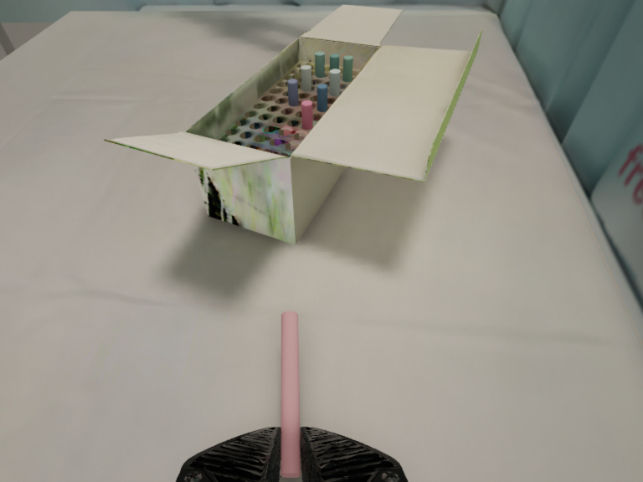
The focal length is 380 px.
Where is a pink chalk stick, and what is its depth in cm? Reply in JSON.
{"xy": [294, 465], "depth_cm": 14.6}
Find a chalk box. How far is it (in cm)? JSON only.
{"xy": [254, 188], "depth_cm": 25.1}
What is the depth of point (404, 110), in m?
0.239
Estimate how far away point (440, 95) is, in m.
0.247
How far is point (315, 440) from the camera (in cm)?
13.4
